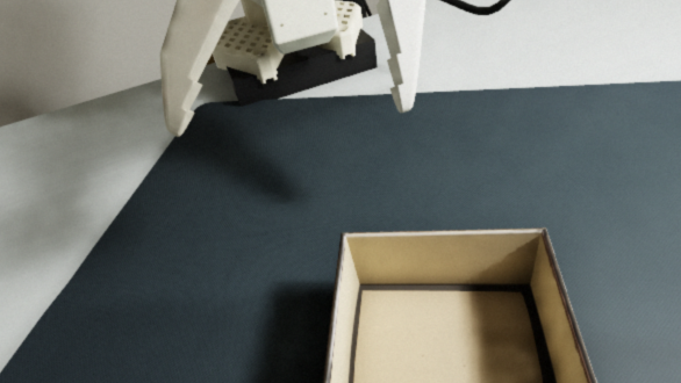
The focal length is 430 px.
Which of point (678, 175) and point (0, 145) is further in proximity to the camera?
point (0, 145)

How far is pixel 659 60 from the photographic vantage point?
0.862 ft

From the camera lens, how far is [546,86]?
0.26 meters

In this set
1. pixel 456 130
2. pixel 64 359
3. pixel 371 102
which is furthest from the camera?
pixel 371 102

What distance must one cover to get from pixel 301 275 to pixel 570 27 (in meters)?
0.27

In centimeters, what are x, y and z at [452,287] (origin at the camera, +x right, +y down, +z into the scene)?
(4.1, 3.5, 15.6)

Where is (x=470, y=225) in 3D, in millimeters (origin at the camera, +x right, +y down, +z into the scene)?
(55, 15, 184)

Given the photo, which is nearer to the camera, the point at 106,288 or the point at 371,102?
the point at 106,288

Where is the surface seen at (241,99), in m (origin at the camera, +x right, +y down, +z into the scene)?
(-0.065, -0.061, 0.285)

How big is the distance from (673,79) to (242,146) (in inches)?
9.83

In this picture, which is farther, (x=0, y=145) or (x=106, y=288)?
(x=0, y=145)

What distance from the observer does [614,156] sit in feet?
0.67

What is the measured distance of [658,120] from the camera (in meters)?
0.22

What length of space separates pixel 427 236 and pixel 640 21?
0.28 metres

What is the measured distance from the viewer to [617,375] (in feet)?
0.43

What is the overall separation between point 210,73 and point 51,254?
18.2 centimetres

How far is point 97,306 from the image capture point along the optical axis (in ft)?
0.59

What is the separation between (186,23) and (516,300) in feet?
0.47

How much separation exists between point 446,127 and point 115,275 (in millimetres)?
180

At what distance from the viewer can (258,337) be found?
0.16 m

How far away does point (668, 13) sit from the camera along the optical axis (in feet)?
1.01

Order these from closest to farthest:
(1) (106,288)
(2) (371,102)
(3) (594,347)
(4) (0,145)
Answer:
(3) (594,347) → (1) (106,288) → (2) (371,102) → (4) (0,145)

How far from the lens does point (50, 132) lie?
304 mm
